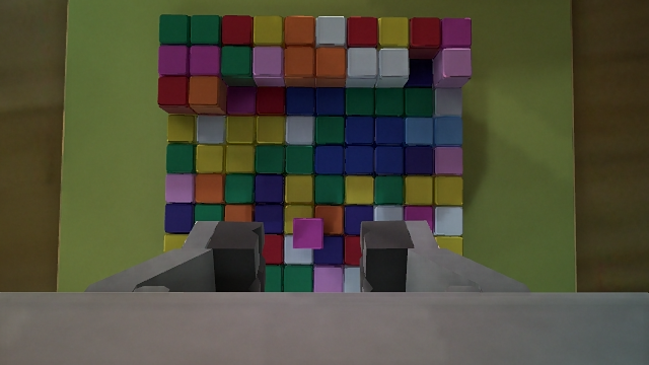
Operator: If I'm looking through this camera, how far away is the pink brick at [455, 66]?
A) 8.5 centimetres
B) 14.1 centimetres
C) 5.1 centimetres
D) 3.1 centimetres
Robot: B) 14.1 centimetres
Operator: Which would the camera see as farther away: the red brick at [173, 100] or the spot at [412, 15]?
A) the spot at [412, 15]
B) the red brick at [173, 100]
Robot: A) the spot at [412, 15]
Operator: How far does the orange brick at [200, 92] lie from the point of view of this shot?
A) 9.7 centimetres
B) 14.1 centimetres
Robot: B) 14.1 centimetres
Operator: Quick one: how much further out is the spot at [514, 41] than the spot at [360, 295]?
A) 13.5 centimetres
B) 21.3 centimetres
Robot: A) 13.5 centimetres
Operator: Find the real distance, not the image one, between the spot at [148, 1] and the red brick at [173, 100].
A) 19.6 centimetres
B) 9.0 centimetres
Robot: B) 9.0 centimetres
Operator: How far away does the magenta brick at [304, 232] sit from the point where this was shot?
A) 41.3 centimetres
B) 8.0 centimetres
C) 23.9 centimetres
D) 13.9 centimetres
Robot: D) 13.9 centimetres
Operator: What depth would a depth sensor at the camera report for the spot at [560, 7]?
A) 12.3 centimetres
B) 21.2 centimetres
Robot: B) 21.2 centimetres
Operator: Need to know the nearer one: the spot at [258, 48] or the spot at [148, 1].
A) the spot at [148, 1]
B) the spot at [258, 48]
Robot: B) the spot at [258, 48]
